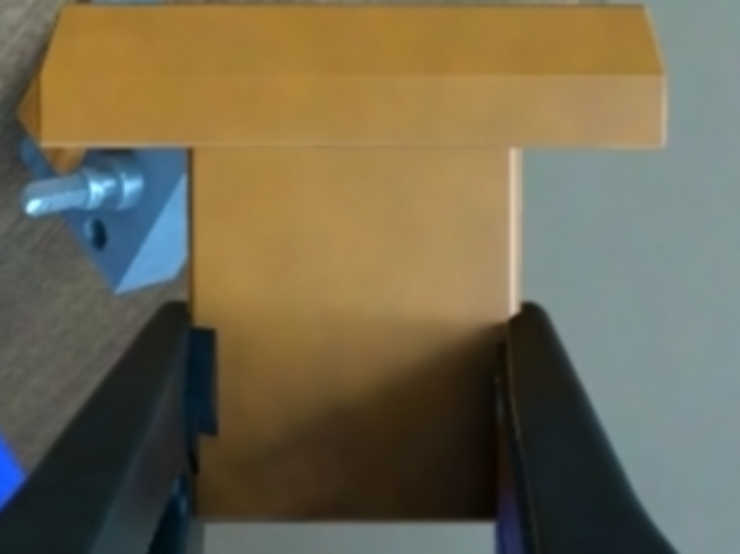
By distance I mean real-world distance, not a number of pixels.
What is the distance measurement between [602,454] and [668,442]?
2.066 ft

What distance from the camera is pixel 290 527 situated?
84.1cm

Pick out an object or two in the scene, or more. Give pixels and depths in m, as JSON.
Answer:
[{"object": "orange block", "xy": [360, 203], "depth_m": 0.135}]

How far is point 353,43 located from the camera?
13.4 cm

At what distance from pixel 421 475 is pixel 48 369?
23.06 inches

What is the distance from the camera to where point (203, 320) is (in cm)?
13.7

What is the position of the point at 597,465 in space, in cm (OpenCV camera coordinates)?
(1.6, 1.3, 11.4)

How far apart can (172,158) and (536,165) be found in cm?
31.3

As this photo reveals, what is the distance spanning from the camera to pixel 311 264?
0.14 meters

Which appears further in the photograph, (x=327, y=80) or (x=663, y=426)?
(x=663, y=426)

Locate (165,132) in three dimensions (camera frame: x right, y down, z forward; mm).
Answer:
(-17, -12, 135)

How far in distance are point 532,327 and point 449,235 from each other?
0.034 feet

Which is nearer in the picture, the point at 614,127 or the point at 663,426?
the point at 614,127

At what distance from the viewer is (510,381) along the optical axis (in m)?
0.13

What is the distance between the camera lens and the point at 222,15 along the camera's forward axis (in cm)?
13.5

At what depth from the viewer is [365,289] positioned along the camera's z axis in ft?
0.45

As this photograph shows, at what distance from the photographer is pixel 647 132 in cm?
13.3

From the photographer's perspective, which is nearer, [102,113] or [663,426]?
[102,113]
